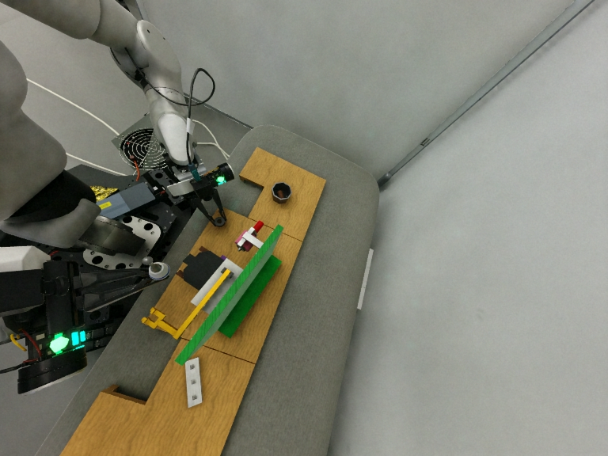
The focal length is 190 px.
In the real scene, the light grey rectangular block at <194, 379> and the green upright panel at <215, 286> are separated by 29 cm, point to point.
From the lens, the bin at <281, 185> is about 54 cm away.
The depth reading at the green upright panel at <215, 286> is 23 cm.
